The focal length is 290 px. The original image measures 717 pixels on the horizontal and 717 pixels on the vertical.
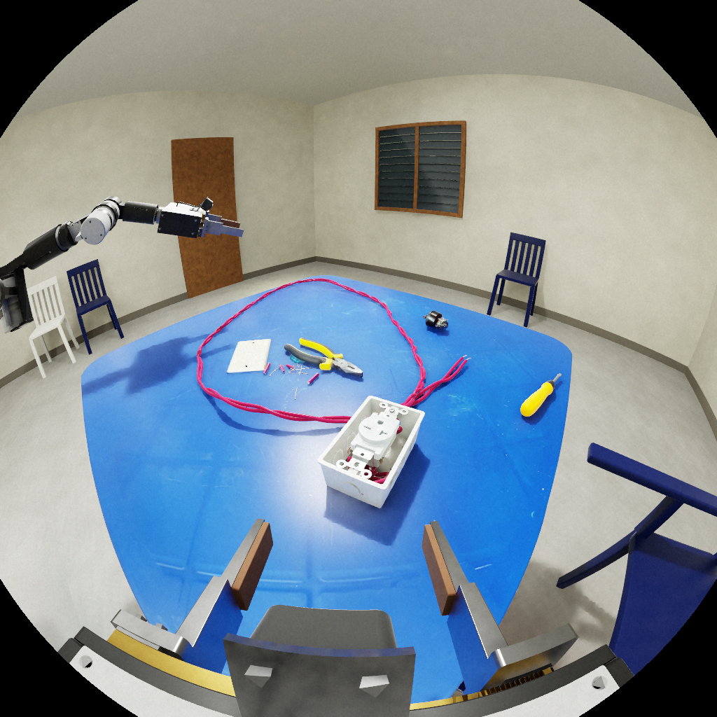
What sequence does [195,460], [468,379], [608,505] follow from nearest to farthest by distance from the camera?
[195,460] → [468,379] → [608,505]

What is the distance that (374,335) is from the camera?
22.58 inches

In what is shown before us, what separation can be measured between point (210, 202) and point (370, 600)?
672mm

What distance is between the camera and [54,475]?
862 mm

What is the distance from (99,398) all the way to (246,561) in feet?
1.662

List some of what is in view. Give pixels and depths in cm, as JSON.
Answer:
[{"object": "yellow handled screwdriver", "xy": [543, 393], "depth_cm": 37.1}, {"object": "cream cover plate", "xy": [240, 359], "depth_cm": 48.3}, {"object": "red twisted wires", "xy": [297, 417], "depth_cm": 34.1}, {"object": "white socket", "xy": [377, 438], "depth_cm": 26.3}]

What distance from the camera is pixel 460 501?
255 mm

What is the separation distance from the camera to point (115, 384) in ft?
1.345

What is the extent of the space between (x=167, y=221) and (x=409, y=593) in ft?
2.101

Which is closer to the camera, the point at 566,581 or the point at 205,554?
the point at 205,554

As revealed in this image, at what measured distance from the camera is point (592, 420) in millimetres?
1339

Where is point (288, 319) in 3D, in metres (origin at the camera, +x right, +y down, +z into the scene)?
(-0.158, -0.088, 0.641)

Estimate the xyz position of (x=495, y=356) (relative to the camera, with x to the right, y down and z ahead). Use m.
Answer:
(0.258, -0.005, 0.505)

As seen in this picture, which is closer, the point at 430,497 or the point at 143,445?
the point at 430,497

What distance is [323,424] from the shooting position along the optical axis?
35.6 centimetres

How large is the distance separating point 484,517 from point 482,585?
0.236 ft

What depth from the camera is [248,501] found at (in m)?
0.253

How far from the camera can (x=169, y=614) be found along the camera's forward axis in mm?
136
